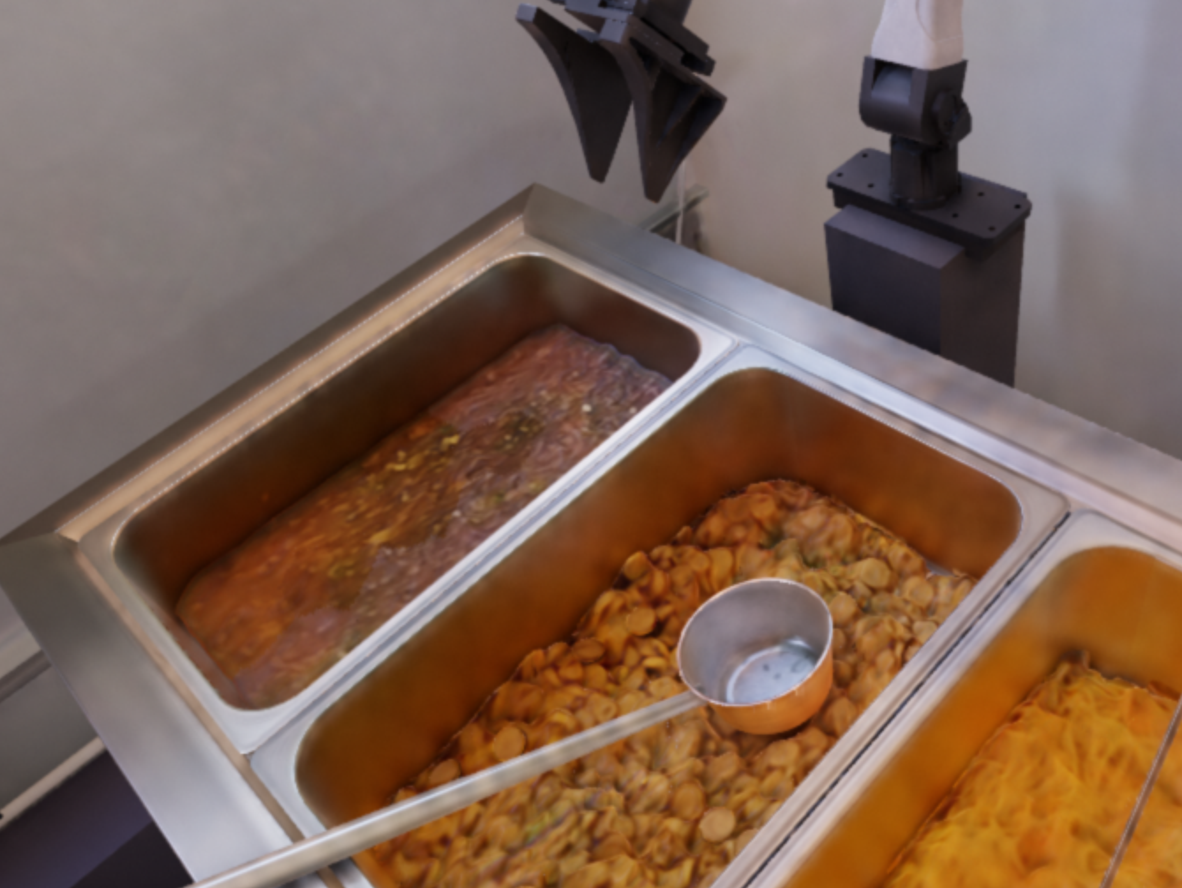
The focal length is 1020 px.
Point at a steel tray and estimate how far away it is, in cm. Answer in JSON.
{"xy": [376, 387], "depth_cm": 104.6}
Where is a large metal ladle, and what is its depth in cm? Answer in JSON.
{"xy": [773, 624], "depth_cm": 86.9}
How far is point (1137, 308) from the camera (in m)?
1.240
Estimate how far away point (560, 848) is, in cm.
75.8
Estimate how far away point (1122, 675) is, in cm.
80.0
